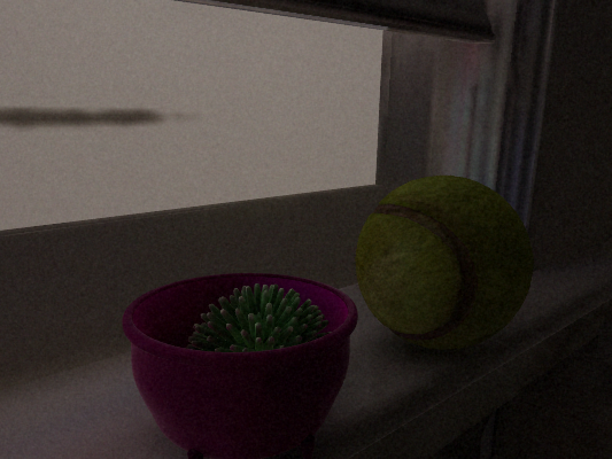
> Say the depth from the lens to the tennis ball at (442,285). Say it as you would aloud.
Eighteen centimetres
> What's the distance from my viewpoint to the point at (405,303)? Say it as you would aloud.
Eighteen centimetres
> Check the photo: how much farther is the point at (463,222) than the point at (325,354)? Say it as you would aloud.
Five centimetres
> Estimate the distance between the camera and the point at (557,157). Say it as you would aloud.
Thirty centimetres
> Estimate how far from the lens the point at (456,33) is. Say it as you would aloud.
Twenty-three centimetres
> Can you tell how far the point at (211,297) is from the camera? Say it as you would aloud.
Seventeen centimetres
